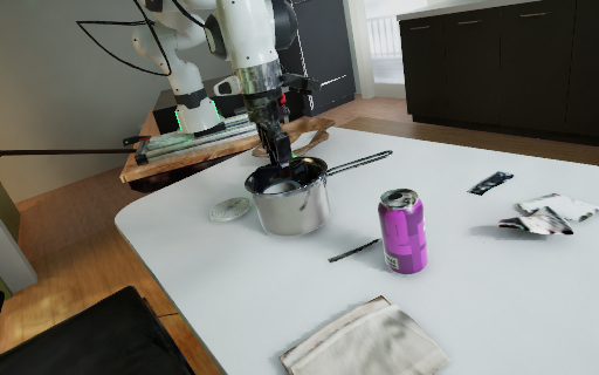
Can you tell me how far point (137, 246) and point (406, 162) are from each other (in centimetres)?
67.2

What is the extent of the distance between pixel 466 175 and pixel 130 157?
1230mm

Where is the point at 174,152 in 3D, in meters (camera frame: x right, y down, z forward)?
(-0.459, -0.127, 1.372)

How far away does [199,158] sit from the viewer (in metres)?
1.334

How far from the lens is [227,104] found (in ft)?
5.678

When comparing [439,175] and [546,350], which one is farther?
[439,175]

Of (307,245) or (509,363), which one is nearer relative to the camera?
(509,363)

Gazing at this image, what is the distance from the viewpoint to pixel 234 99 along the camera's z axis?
1.729m

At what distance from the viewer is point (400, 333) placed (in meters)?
0.462

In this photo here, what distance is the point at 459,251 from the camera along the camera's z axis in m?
0.596

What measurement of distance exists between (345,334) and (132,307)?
0.737 m

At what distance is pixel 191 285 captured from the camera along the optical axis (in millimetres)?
670

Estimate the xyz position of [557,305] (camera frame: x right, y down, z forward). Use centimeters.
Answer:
(32.4, 14.8, 46.7)

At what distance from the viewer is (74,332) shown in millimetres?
954

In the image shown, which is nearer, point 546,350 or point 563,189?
point 546,350

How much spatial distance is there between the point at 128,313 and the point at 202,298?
0.470 metres

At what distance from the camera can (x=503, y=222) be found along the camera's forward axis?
58.0cm
